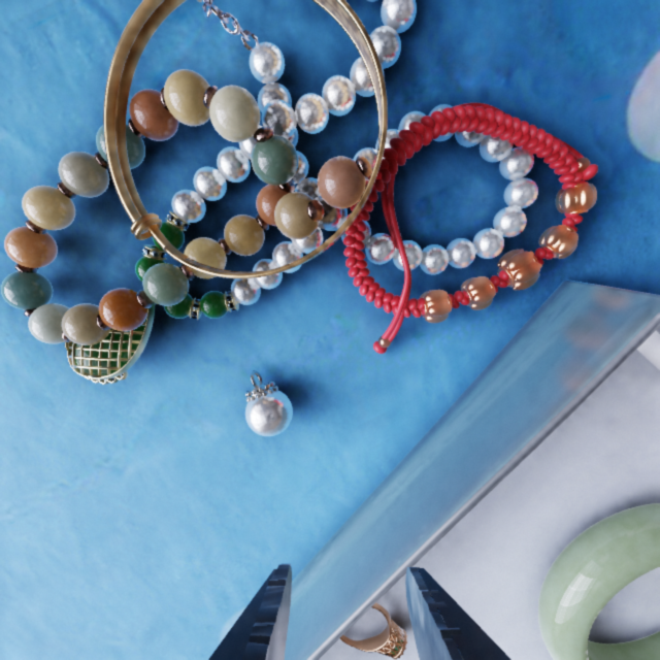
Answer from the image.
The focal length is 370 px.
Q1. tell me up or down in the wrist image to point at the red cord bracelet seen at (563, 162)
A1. Camera frame says up.

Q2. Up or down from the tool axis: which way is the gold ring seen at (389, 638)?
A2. You'd move down.

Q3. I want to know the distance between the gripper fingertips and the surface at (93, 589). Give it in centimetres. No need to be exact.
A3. Something like 11 cm.

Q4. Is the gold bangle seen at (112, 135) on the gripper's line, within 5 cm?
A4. no

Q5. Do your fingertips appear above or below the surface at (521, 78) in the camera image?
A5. The fingertips appear below the surface at (521, 78) in the camera image.

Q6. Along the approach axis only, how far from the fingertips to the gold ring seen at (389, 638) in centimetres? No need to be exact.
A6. Looks like 6 cm.

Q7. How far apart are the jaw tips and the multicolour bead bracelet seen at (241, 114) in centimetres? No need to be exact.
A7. approx 9 cm

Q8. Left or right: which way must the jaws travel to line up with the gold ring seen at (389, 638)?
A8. Pretty sure it's right.

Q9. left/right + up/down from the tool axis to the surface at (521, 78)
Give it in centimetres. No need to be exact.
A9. Adjust 5 cm right and 11 cm up.

